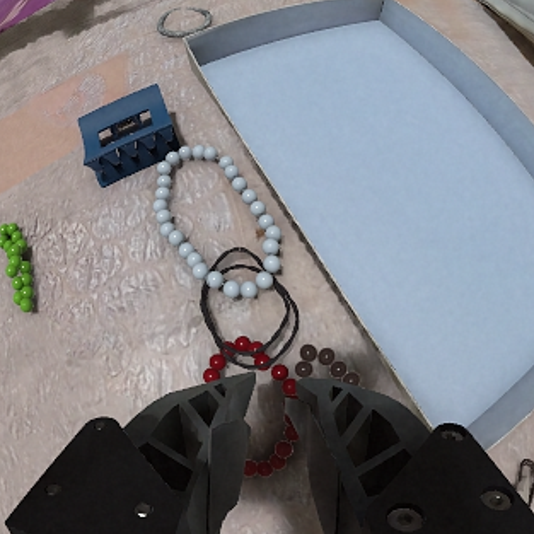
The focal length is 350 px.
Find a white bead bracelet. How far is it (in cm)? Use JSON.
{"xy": [270, 261], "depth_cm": 19.0}
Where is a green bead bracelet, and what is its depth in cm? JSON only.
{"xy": [23, 282], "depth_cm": 18.6}
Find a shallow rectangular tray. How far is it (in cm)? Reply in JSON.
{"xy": [371, 135], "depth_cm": 23.3}
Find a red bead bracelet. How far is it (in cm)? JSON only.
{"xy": [280, 451], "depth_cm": 16.5}
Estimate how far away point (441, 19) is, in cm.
28.2
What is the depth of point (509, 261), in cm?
21.2
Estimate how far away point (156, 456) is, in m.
0.062
